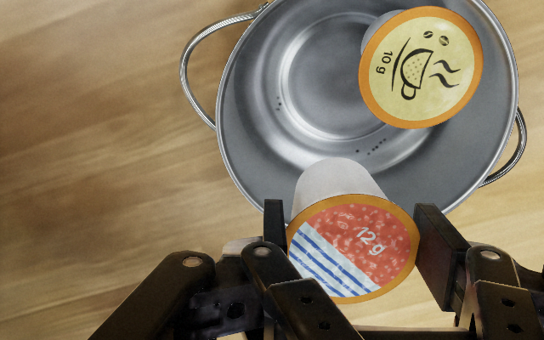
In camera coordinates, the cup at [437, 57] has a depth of 182 mm.
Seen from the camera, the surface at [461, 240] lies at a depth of 139 mm.
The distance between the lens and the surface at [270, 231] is 142 mm.
